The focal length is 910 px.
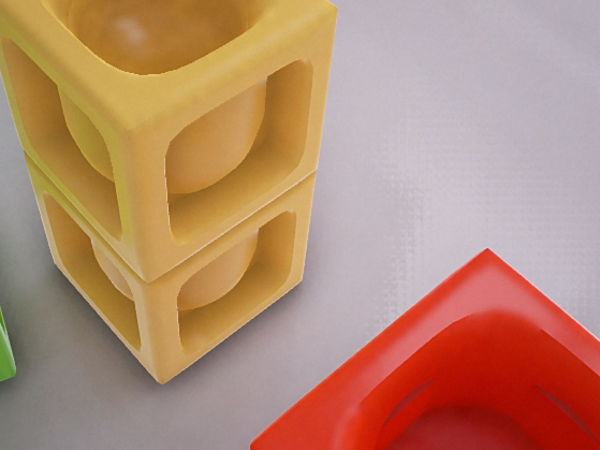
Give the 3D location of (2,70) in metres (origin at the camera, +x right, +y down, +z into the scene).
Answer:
(-0.054, -0.028, 0.163)

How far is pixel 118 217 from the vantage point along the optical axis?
167 mm

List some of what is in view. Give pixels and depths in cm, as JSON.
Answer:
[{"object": "yellow cube", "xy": [151, 104], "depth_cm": 13.4}]

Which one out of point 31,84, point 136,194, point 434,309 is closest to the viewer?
point 434,309

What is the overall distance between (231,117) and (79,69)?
0.092ft

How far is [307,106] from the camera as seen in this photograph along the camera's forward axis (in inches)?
6.47

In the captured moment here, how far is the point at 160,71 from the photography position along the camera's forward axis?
0.156m

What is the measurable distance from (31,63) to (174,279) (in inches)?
1.88

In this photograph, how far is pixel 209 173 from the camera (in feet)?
0.535

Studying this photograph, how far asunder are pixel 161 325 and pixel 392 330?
7.8 centimetres

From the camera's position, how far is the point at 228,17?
0.526 ft

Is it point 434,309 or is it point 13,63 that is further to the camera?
point 13,63

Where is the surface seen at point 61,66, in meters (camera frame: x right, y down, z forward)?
(-0.037, -0.025, 0.139)

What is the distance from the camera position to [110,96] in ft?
0.443

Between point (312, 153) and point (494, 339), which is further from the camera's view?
point (312, 153)

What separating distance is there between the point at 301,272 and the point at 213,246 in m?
0.045

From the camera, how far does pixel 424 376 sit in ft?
0.388

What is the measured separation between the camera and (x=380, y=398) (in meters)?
0.111
